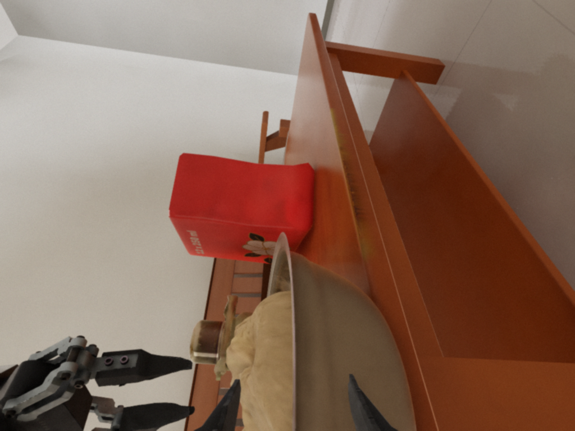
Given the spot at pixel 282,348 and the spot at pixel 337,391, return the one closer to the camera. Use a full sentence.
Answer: Between the spot at pixel 337,391 and the spot at pixel 282,348, the nearer to the camera turns out to be the spot at pixel 337,391.
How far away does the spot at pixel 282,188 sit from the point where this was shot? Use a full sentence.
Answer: The range from the camera to the spot at pixel 282,188 is 0.539 meters.
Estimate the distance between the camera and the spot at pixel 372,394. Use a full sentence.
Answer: The estimated depth of the spot at pixel 372,394 from the camera is 0.150 meters.
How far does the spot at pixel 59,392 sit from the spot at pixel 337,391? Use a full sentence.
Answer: The straight-line distance between the spot at pixel 337,391 and the spot at pixel 59,392 is 0.187 meters.
